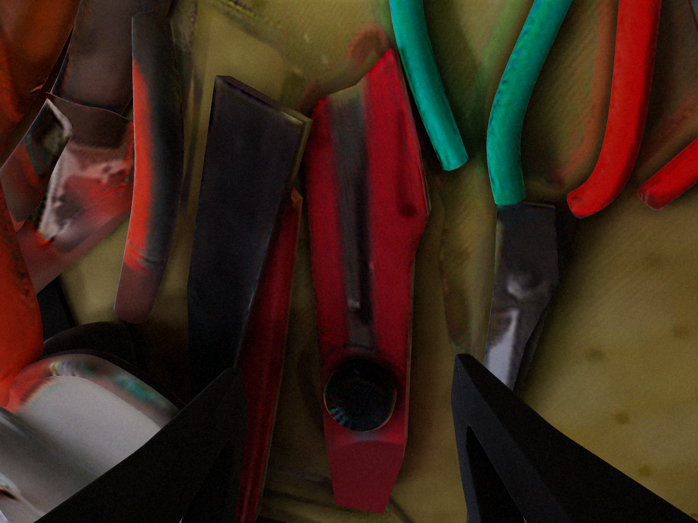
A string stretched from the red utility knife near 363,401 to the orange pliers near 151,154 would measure 3.9 inches.
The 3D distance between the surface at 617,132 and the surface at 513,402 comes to 3.5 inches.
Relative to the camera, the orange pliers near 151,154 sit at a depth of 5.6 inches.
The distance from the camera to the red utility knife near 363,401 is 6.5 inches.
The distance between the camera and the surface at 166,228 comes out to 6.0 inches.
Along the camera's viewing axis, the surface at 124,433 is 5.6 inches out.
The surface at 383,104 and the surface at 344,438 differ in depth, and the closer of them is the surface at 383,104.
